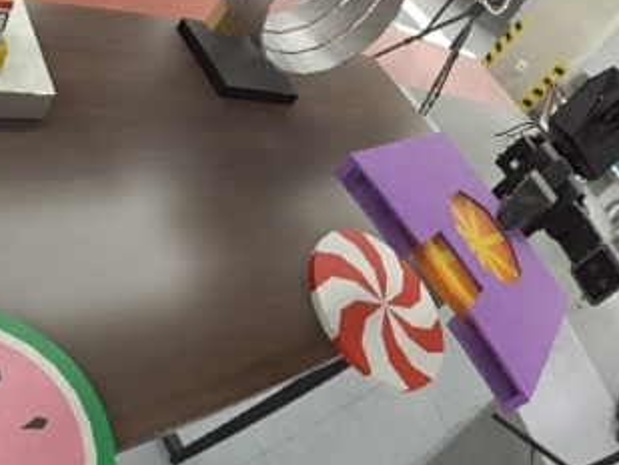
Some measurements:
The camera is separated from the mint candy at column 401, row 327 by 40 centimeters.
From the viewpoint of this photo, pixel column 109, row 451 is 21 centimeters away.
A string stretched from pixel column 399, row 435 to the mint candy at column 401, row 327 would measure 145 centimeters.
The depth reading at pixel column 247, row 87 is 45 centimeters.
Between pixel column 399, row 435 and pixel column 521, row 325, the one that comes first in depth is pixel column 521, row 325.
